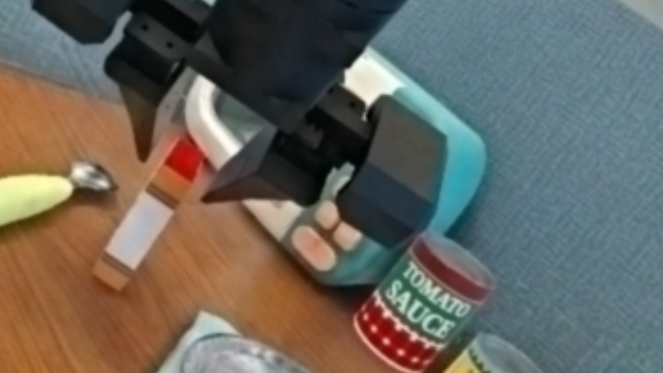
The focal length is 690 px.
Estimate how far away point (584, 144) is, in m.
0.530
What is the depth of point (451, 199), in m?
0.507
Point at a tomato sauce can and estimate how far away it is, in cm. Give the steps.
Pixel: (406, 315)
Endpoints: (388, 273), (456, 333)
Apparent size = √((456 - 388)² + (333 - 273)²) = 91 px
Physical size ≈ 6.3 cm
Depth = focal length · physical size / apparent size = 690 · 6.3 / 91 = 47.8 cm
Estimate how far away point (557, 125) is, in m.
0.544
